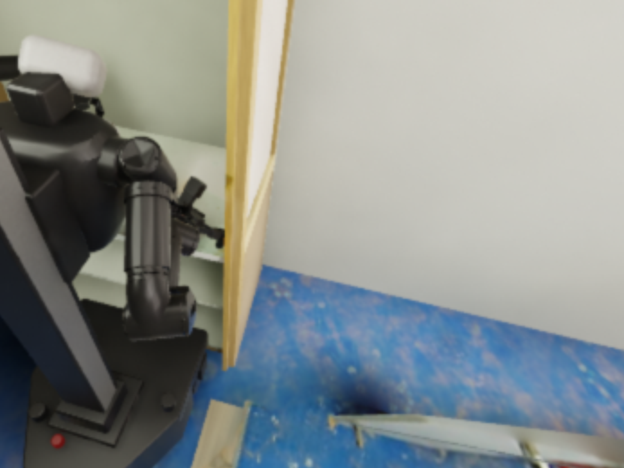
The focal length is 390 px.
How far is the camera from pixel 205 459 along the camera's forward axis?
1.582 meters

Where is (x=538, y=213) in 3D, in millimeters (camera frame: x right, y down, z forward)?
(899, -99, 1718)

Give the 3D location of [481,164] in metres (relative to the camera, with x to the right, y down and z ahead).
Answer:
(0.634, -0.277, 1.575)

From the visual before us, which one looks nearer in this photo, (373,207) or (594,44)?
(594,44)

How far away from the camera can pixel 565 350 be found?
2.249 meters

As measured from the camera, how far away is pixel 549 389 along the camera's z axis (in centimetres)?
208.7

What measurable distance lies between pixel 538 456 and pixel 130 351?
171.8 cm

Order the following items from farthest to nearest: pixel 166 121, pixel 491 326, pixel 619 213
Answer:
pixel 491 326
pixel 619 213
pixel 166 121

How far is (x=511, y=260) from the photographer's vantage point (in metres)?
1.940

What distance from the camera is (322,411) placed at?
180.4 centimetres

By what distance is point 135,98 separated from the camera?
1.463m

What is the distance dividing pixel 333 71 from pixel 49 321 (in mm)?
1145

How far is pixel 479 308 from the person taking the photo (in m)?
2.242

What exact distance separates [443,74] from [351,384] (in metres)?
1.368

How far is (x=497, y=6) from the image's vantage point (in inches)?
45.65

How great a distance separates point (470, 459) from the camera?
5.936ft

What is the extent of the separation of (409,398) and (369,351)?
25.0 centimetres

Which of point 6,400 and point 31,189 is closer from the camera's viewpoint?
point 31,189

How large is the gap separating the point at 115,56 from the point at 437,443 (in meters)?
2.036

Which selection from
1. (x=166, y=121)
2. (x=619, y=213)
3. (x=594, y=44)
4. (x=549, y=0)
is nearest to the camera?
(x=549, y=0)

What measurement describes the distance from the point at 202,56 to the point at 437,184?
1.061 meters

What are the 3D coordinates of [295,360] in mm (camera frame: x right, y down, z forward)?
(-92, 583, 1922)

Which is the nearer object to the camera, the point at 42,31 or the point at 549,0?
the point at 549,0
